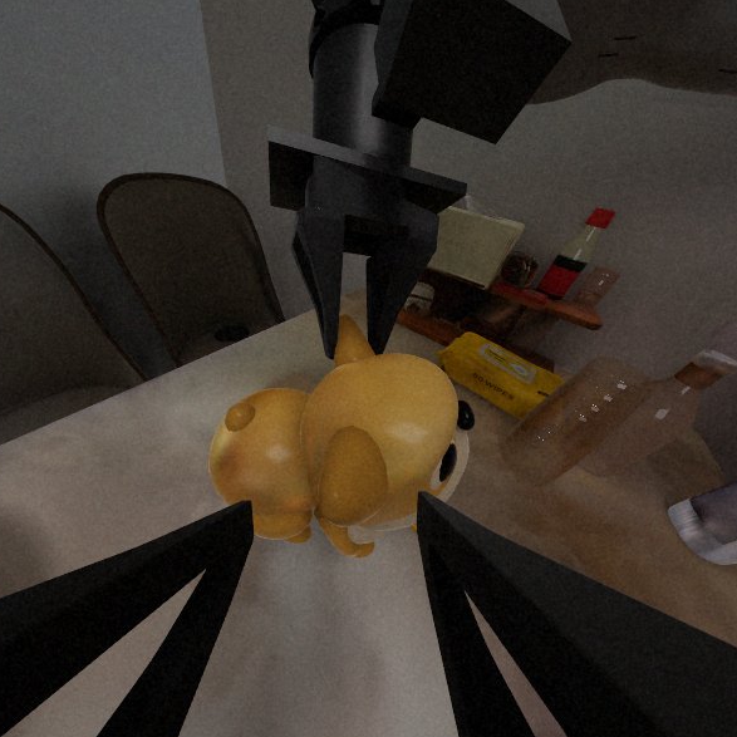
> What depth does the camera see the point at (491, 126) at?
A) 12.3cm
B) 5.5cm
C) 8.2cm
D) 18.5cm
C)
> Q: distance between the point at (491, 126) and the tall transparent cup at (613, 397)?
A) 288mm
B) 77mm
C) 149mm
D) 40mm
A)
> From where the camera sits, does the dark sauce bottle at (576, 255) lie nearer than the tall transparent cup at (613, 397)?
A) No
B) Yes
A)
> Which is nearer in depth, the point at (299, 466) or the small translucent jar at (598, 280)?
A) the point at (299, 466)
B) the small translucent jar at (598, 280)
A)
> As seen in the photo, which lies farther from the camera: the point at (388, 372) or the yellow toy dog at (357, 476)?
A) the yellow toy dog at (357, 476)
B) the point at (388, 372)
B)
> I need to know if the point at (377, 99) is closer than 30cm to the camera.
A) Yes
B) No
A)
